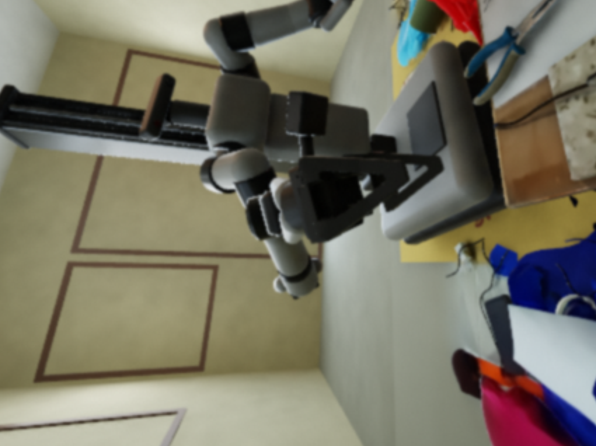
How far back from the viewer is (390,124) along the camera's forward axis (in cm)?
91.7

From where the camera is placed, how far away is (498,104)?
313 millimetres

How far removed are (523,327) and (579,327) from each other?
0.109 meters

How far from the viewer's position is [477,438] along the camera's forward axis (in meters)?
0.773

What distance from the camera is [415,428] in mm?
1080

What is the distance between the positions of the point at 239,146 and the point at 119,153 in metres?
0.394

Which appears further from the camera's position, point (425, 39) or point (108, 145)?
point (425, 39)

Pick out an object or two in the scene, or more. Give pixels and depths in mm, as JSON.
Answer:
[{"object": "white sheet", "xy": [579, 344], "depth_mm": 449}]

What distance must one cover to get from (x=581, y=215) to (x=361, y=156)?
51.1 cm

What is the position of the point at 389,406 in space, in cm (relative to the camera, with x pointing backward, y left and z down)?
(-129.7, -40.9, 73.7)

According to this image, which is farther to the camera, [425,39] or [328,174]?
[425,39]

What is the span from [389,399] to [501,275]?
86.8 cm

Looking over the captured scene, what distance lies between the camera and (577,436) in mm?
489

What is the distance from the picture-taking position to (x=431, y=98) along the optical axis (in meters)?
0.653

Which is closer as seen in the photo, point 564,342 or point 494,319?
point 564,342

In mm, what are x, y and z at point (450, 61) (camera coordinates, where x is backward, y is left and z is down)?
(-626, -402, -431)

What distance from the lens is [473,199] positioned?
56.5 centimetres

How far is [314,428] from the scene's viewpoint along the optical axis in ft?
5.790
